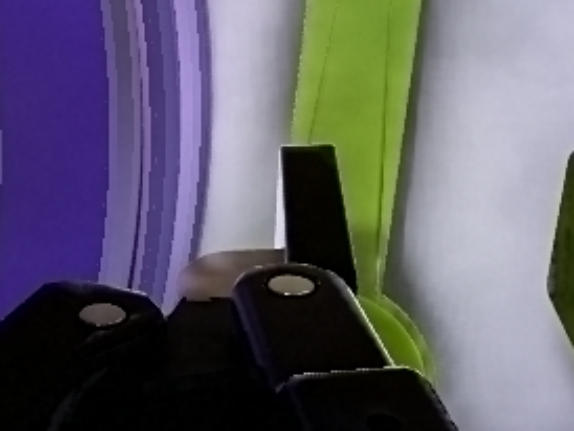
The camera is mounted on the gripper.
Checking: how far is the green measuring spoon at [376, 49] from my camera right now in mm?
210

Please give distance of the spot at [426, 308] from the green measuring spoon at [376, 49]. Give it in mm.
54

I need to know which is nearer the camera, the spot at [145, 419] or the spot at [426, 308].
spot at [145, 419]

How far back from the lens is the spot at [317, 93] in mm?
211

